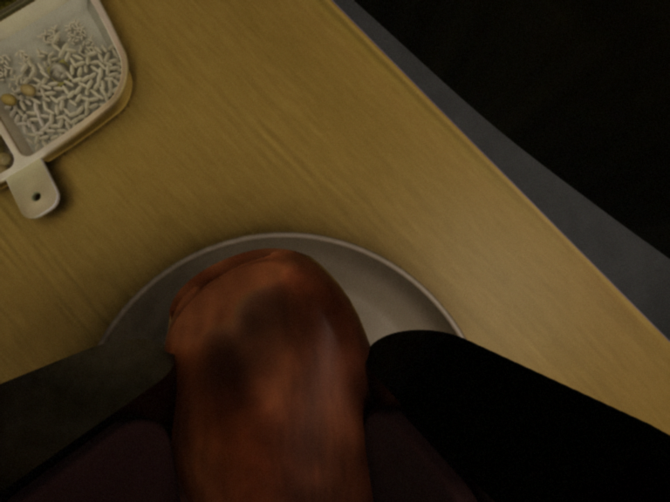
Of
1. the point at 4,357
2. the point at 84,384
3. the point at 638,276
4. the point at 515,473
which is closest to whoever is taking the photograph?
the point at 515,473

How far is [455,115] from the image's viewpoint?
3.466ft

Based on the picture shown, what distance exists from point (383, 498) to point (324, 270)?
1.53 inches

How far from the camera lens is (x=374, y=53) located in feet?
0.989

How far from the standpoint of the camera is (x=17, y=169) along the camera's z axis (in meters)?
0.272

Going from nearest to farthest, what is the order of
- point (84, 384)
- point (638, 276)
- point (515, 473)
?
1. point (515, 473)
2. point (84, 384)
3. point (638, 276)

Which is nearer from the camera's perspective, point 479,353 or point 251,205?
point 479,353

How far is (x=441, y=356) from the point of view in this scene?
8.7cm

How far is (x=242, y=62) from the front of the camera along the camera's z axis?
0.301m

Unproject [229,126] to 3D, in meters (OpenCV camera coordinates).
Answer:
(-0.062, -0.074, 0.298)

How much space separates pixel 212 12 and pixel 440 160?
0.537 feet

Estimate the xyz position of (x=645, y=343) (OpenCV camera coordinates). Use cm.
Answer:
(17.8, 5.3, 28.9)

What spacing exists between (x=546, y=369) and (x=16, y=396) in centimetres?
27.3

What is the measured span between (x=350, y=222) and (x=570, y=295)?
5.26 inches

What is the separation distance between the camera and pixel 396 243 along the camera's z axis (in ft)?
0.960

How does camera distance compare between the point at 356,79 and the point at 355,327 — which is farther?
the point at 356,79

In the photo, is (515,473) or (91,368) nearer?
(515,473)

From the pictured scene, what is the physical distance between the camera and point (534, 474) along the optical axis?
0.061 meters

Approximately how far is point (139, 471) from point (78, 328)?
0.793 ft

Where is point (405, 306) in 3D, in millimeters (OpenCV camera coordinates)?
(39, 31, 281)

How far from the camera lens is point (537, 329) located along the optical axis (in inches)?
11.38

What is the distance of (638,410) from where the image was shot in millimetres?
286

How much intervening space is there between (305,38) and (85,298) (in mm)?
200
